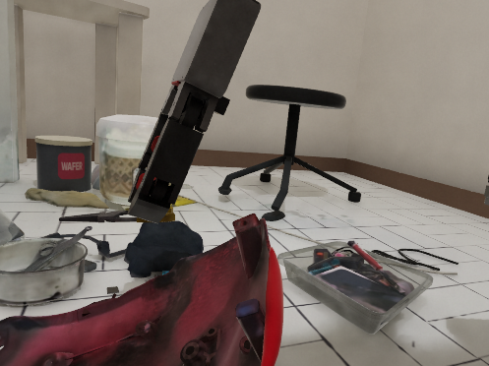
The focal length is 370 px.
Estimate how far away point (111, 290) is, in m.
0.609
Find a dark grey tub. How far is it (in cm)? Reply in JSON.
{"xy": [57, 165], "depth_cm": 114.9}
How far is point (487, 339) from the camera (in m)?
0.591
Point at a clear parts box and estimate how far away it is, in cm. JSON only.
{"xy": [330, 295], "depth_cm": 59.7}
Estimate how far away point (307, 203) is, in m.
1.413
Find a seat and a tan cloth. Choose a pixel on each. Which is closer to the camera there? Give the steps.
Seat: pixel (324, 98), depth ≈ 124.5 cm
Tan cloth: pixel (89, 202), depth ≈ 105.2 cm
Comparison: 105.2 < 124.5
Closer: tan cloth
